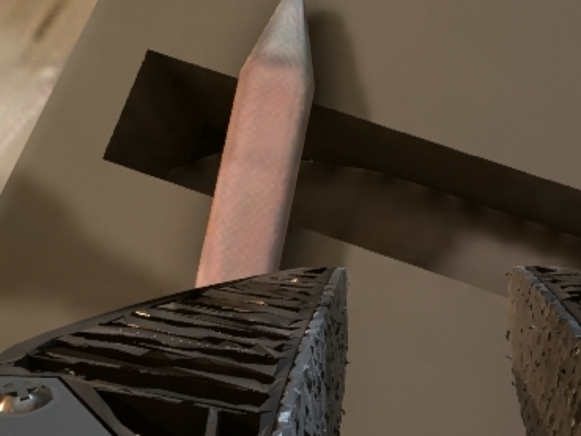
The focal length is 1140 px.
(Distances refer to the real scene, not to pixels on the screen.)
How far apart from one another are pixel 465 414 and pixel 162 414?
0.158 m

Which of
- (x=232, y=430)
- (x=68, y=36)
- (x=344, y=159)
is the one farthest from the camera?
(x=68, y=36)

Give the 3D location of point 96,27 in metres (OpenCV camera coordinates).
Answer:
(-0.045, -0.044, 0.270)

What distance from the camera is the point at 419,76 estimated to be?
0.256 m

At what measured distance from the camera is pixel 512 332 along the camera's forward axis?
0.138 m

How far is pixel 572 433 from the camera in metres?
0.104

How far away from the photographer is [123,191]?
26.1 cm

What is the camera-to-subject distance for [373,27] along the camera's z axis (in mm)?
260

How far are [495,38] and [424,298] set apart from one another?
0.201 ft

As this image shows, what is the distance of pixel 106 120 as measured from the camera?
26.5 centimetres

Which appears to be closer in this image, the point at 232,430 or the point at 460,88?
the point at 232,430

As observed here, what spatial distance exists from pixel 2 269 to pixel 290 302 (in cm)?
15.9

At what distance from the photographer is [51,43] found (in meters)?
0.344

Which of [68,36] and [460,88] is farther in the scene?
[68,36]

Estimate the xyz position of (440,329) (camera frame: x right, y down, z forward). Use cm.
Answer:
(3.2, 2.4, 24.4)

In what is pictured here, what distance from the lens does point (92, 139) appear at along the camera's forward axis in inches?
10.41

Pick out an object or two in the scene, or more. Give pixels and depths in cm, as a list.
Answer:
- pinkish pencil (265, 183): 24.8 cm

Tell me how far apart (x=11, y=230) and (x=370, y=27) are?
0.306 feet
